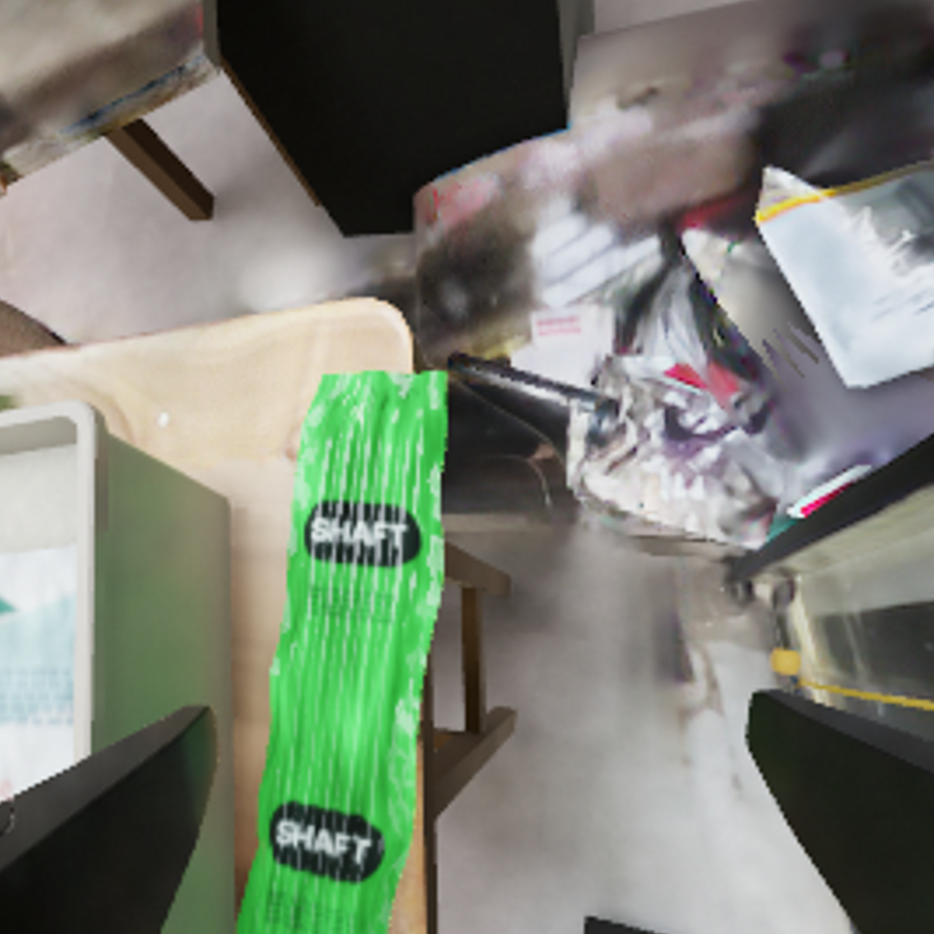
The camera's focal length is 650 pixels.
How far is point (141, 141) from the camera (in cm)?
100.6
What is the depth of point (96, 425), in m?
0.190
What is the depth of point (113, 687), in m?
0.195
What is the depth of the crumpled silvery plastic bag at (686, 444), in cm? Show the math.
True size: about 16.9 cm
Opposite edges: (662, 524), (705, 385)
Size in the image = sqrt((705 - 662)^2 + (524 - 385)^2) = 145 px
Distance = focal length * true size / size in the image = 650 * 16.9 / 145 = 75.8 cm
